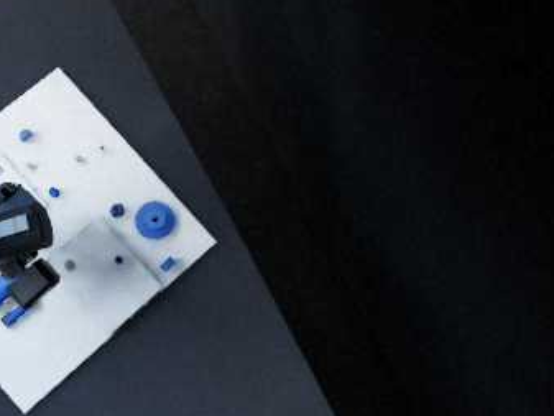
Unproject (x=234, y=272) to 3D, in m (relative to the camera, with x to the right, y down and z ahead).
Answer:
(-0.068, 0.102, 1.153)

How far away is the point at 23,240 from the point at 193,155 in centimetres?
40.3

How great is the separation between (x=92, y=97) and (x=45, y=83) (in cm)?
7.9

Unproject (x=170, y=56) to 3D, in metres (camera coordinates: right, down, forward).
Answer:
(-0.313, -0.443, 2.109)

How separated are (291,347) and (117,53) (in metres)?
0.557

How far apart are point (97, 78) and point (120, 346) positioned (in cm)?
43.4

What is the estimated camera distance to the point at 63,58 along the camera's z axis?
46.21 inches

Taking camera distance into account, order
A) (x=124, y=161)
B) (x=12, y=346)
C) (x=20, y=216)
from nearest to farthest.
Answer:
(x=20, y=216) → (x=12, y=346) → (x=124, y=161)

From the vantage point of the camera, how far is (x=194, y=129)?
2.080 meters

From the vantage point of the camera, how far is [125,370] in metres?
1.099

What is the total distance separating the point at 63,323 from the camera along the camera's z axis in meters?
1.091

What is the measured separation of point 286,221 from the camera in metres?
2.073

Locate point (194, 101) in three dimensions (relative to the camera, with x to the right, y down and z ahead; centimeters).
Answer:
(-23.9, -31.0, 209.6)

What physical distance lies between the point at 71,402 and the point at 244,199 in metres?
1.057

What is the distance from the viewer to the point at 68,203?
3.692 feet

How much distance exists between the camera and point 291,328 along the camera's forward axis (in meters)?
2.018

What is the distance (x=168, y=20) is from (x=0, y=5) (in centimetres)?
99.0

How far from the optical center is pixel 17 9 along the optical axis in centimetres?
117.7

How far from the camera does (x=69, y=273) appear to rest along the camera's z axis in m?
1.093

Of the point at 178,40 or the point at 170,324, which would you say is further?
the point at 178,40

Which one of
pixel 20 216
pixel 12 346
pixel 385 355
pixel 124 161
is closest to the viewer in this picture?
pixel 20 216

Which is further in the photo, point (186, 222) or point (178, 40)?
point (178, 40)

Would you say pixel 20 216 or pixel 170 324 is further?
pixel 170 324
